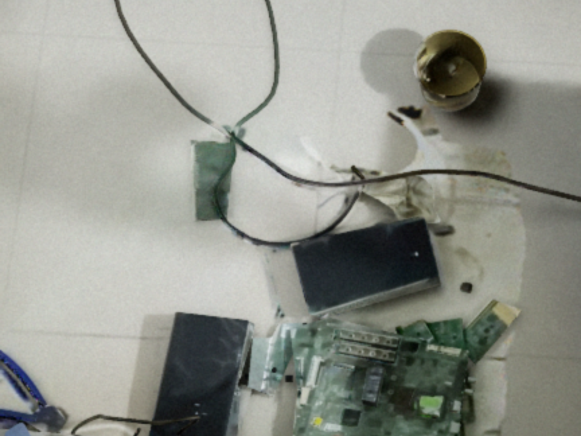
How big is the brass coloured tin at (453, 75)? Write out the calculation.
Physical size: about 10.1 cm
Opposite edges: (438, 31), (464, 107)
Apparent size = sqrt((464 - 438)^2 + (107 - 31)^2) = 80 px
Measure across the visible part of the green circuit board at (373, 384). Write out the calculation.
Physical size: about 20.1 cm
Opposite edges: (297, 384), (465, 384)
Apparent size = 465 - 297 = 168 px
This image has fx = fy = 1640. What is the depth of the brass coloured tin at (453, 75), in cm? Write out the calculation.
Depth = focal length * physical size / apparent size = 1640 * 10.1 / 80 = 207.1 cm
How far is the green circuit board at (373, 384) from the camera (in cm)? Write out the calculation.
Depth = focal length * physical size / apparent size = 1640 * 20.1 / 168 = 196.2 cm
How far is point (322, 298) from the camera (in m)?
1.982
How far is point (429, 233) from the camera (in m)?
2.039
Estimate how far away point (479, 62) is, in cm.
207.1
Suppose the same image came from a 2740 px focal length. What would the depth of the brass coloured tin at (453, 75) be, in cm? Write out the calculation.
Depth = focal length * physical size / apparent size = 2740 * 10.1 / 80 = 345.9 cm
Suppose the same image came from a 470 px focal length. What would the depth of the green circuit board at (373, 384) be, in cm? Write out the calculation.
Depth = focal length * physical size / apparent size = 470 * 20.1 / 168 = 56.2 cm
